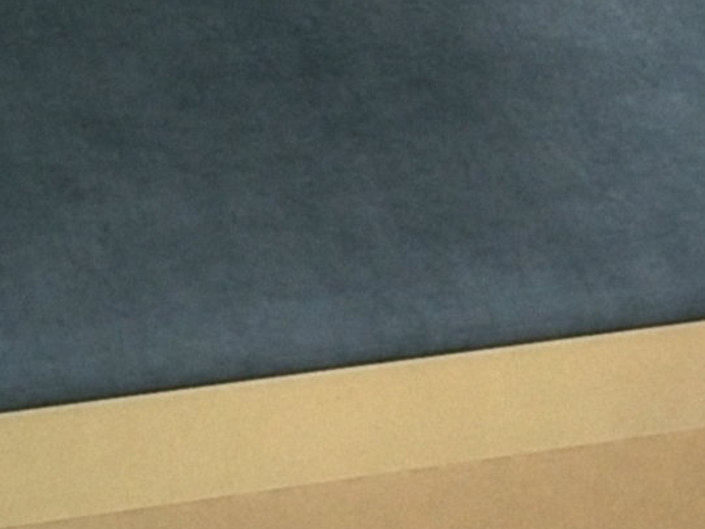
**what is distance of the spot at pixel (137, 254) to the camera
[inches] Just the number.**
16.7

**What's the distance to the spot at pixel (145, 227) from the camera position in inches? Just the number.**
16.9

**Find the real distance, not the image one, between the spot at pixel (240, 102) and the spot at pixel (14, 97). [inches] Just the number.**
1.5

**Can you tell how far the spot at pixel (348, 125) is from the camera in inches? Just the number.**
17.8

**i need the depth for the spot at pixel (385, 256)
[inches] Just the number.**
16.9

